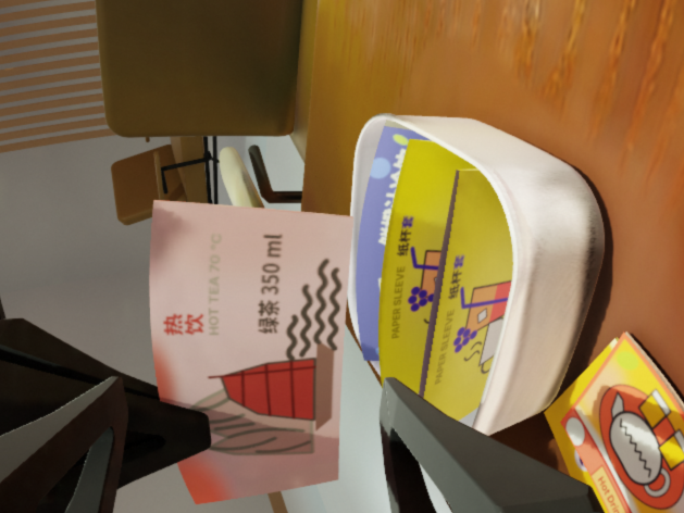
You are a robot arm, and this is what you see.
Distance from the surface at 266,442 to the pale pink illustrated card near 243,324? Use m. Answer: approximately 0.048 m
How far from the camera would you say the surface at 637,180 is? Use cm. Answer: approximately 17.8 cm
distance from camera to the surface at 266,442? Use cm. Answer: approximately 18.4 cm
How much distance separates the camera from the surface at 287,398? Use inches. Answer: approximately 6.9 in
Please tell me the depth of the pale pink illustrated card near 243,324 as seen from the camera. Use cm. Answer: approximately 16.3 cm
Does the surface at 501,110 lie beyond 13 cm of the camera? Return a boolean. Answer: true
